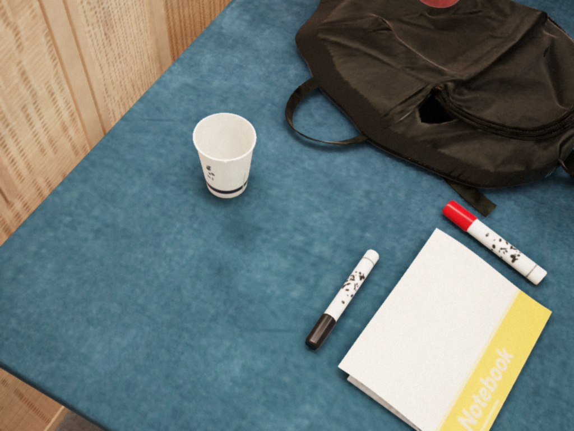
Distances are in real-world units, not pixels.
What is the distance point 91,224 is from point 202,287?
162 mm

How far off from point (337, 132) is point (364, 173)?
7.7 centimetres

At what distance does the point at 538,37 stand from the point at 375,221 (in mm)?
388

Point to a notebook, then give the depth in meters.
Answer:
(458, 340), 0.649 meters

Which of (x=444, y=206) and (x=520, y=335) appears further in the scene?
(x=444, y=206)

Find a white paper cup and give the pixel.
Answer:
[222,142]

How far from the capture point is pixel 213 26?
930mm

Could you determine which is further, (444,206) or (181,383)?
(444,206)

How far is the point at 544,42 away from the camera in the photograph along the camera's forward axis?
0.854 metres

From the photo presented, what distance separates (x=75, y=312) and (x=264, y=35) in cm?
51.0

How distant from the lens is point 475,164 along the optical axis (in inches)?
29.90

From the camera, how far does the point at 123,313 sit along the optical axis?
26.04 inches

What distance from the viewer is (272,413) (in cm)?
61.1

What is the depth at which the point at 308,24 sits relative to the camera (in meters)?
0.909

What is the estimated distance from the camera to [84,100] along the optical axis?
849mm

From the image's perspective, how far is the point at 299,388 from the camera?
0.627m

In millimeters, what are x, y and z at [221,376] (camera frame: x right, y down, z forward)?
(-70, 171, 629)

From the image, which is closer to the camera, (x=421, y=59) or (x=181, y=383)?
(x=181, y=383)

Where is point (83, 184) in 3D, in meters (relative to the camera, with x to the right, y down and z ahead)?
(-0.258, -0.039, 0.754)

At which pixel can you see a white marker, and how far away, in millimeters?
(459, 212), 734 millimeters
